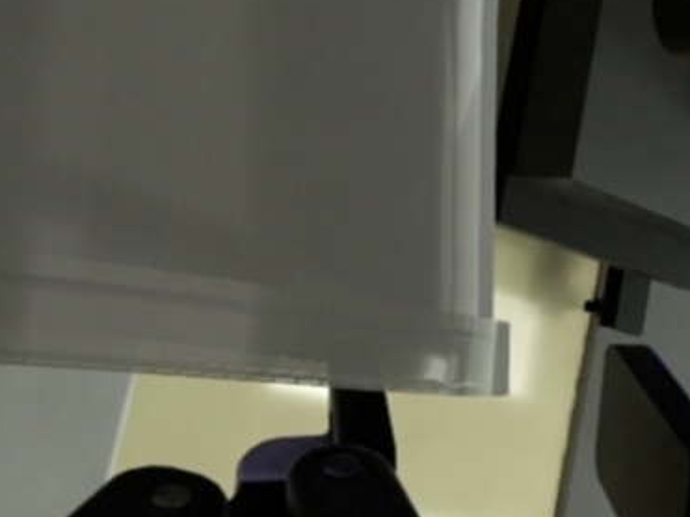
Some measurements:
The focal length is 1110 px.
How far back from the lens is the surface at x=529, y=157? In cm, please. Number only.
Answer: 136.4
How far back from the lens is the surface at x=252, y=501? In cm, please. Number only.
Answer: 12.9
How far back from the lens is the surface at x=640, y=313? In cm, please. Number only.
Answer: 162.8
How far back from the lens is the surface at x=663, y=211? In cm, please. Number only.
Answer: 143.6
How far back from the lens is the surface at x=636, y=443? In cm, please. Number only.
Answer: 15.5
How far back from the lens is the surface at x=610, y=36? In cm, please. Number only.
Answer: 134.3
